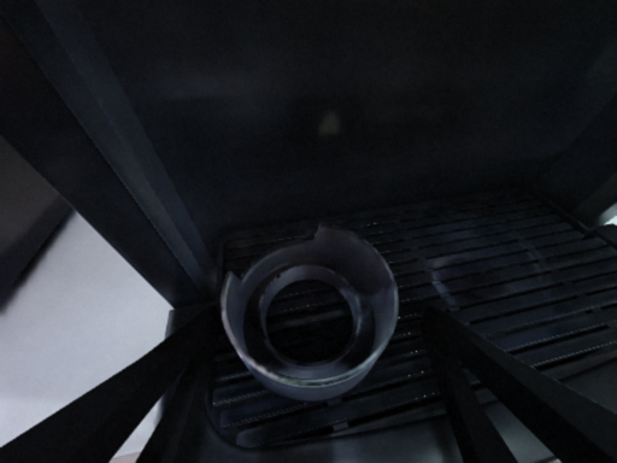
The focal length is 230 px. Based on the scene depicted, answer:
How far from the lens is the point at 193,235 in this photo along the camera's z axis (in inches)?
5.86

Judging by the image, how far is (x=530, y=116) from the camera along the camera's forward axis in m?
0.15

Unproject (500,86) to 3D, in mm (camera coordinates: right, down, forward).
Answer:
(107, -81, 130)

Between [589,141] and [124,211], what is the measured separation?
0.28 m

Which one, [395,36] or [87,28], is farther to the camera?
[395,36]

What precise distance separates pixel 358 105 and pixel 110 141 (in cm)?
10.6

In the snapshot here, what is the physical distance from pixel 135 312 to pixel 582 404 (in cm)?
24.1

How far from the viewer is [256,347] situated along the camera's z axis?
110 millimetres

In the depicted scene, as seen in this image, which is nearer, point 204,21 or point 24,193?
point 204,21

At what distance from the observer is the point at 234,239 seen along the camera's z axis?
159 millimetres

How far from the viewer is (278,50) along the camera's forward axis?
0.10 metres

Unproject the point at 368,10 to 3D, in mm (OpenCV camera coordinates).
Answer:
(24, -89, 94)

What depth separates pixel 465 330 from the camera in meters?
0.08

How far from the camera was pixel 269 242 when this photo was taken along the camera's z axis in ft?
0.52

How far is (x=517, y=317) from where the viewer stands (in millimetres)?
124

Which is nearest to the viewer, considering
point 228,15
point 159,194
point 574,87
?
point 228,15

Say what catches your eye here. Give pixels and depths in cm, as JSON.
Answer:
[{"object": "grey ring", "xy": [357, 270], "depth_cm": 12.8}, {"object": "drip tray grid", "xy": [510, 209], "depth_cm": 18.1}]

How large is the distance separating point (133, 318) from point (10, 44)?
0.19 meters
